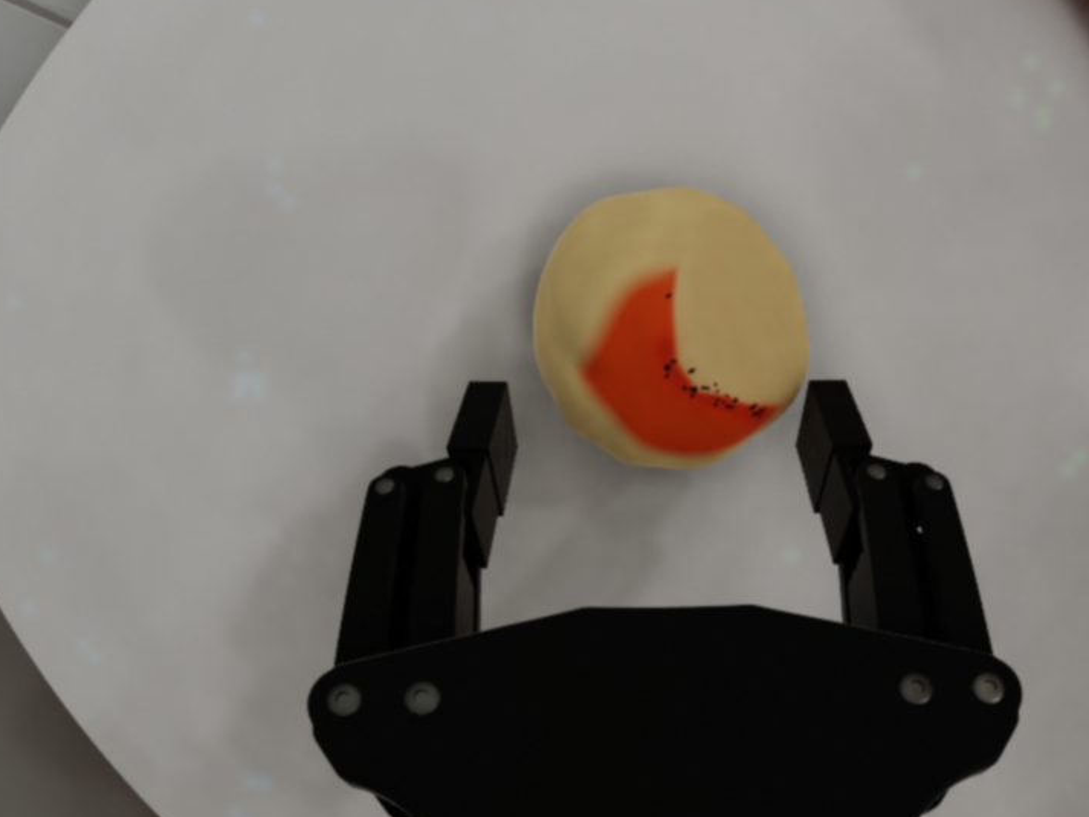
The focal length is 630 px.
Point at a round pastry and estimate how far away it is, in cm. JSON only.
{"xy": [639, 286], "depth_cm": 10.9}
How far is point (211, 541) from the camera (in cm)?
16.5
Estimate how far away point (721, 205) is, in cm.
12.3
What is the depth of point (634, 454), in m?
0.118
